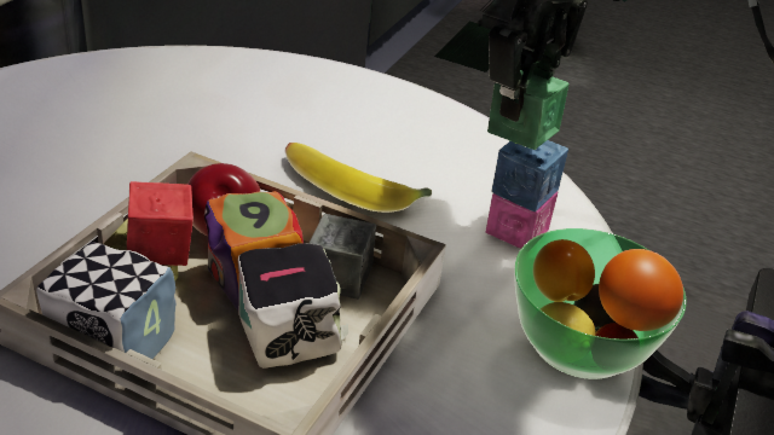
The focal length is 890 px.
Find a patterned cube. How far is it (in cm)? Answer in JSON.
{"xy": [127, 297], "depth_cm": 70.7}
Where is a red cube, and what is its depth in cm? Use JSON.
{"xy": [160, 221], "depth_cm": 75.9}
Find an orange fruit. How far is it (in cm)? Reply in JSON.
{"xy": [627, 295], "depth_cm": 75.3}
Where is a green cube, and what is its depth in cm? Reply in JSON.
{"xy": [532, 131], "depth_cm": 84.5}
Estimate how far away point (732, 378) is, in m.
0.929
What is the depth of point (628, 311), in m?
0.756
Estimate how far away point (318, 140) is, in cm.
108.8
